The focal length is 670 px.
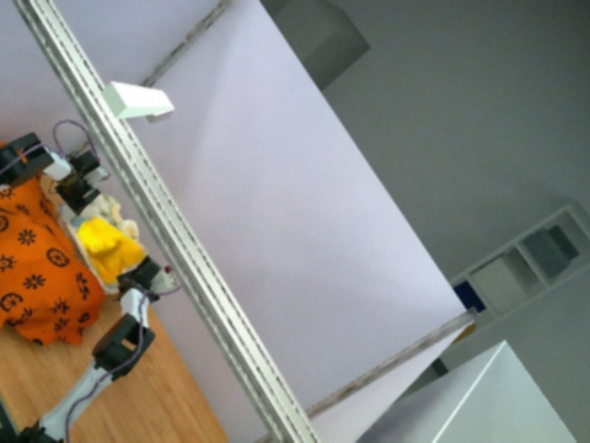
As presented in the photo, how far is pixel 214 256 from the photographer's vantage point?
2.235m

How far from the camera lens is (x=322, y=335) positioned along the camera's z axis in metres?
2.076

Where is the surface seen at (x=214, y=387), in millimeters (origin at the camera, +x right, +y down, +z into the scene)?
(-272, 559, 2270)

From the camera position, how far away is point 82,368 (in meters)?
1.947

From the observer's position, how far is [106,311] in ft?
7.080

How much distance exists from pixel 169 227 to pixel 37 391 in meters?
1.062

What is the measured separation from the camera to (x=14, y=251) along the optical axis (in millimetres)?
1797

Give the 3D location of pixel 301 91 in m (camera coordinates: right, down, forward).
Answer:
(0.021, -0.397, 2.061)

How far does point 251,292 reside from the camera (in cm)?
218.1

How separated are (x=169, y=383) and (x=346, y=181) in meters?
0.873

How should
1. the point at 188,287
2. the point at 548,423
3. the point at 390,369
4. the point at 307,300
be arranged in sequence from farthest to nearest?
the point at 307,300 > the point at 390,369 > the point at 548,423 > the point at 188,287

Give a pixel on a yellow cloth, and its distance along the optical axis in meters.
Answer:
(122, 249), 2.162 meters

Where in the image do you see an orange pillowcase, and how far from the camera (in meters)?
(25, 244), 1.821 meters

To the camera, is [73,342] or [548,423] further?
[73,342]

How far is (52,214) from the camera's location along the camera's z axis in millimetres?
2060

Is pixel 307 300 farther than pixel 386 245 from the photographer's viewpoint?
Yes

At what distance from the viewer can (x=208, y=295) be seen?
3.075 ft

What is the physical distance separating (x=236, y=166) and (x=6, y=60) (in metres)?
0.746

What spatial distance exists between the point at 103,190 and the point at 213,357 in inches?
28.54
